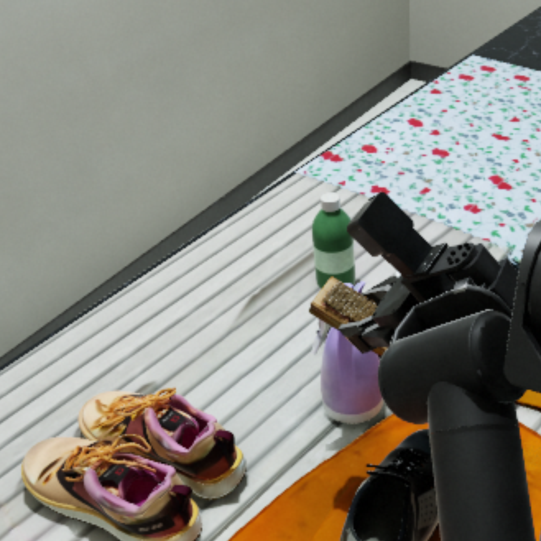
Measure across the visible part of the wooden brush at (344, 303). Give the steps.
Actual span ≈ 4.6 cm
Endpoints: (332, 325), (353, 289)
Apparent span = sqrt((353 - 332)^2 + (325 - 289)^2) = 42 px
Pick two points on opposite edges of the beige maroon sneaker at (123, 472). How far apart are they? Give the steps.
Actual span ≈ 11.5 cm
Endpoints: (97, 527), (141, 437)
Apparent span = sqrt((141 - 97)^2 + (527 - 437)^2) = 100 px
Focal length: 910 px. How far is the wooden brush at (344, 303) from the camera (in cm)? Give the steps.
Depth = focal length * actual span / apparent span = 910 * 4.6 / 42 = 99.7 cm
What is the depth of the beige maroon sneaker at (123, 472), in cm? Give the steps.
Depth = focal length * actual span / apparent span = 910 * 11.5 / 100 = 104.7 cm
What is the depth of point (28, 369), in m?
1.329
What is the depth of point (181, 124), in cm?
274.5
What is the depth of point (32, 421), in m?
1.241
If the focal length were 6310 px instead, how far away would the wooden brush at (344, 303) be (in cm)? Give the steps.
Depth = focal length * actual span / apparent span = 6310 * 4.6 / 42 = 691.1 cm
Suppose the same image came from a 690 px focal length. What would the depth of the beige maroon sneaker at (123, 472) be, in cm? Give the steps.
Depth = focal length * actual span / apparent span = 690 * 11.5 / 100 = 79.3 cm
